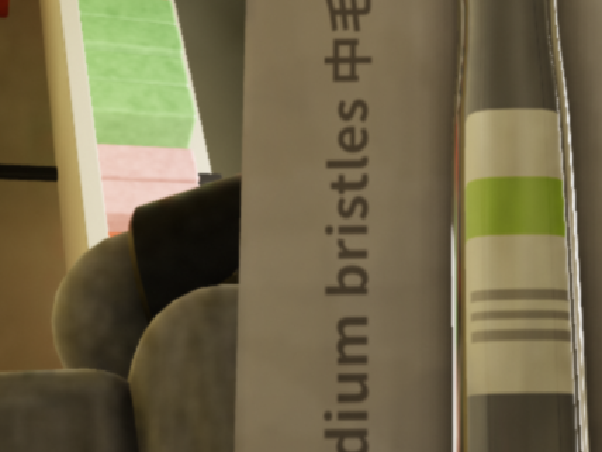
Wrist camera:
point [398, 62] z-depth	13cm.
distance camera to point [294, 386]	12cm.
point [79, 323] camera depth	40cm.
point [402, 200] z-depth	13cm.
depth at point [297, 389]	12cm.
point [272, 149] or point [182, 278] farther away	Point [182, 278].
